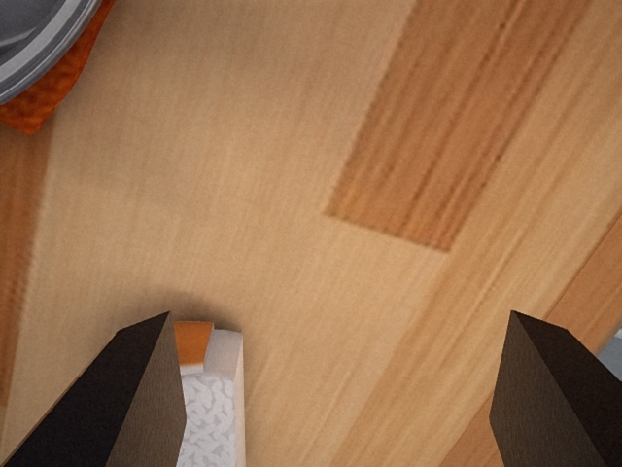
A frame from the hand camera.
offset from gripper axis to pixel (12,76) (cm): left: 5.1, up: 4.8
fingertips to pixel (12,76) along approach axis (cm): 1.4
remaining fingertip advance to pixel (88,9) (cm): 1.0
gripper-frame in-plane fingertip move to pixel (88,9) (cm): left: 3.6, up: 5.8
